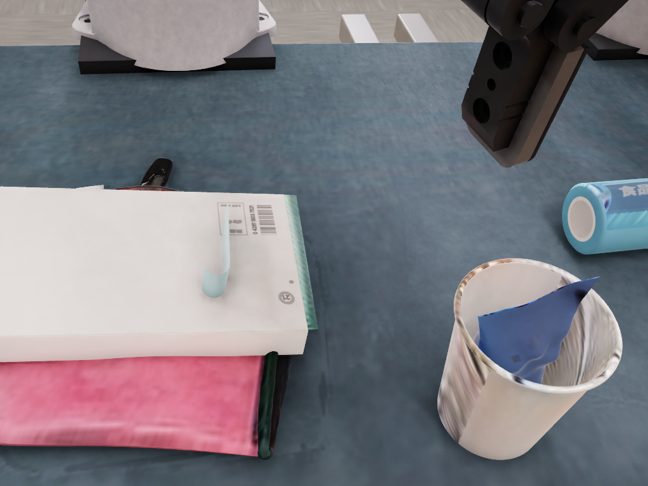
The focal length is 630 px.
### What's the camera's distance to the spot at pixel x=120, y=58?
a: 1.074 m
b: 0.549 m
b: 0.549 m

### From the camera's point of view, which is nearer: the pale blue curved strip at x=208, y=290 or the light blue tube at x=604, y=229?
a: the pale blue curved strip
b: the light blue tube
a: the pale blue curved strip

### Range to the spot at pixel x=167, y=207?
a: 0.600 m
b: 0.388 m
b: 0.388 m

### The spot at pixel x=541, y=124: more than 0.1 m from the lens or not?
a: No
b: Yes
b: Yes

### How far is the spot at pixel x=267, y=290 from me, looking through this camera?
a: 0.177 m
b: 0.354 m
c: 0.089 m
b: 0.354 m

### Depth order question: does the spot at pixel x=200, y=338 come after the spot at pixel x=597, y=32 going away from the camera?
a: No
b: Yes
a: No

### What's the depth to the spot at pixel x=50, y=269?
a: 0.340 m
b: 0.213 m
a: 0.340 m

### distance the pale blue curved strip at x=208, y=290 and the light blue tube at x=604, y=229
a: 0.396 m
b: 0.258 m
b: 0.258 m

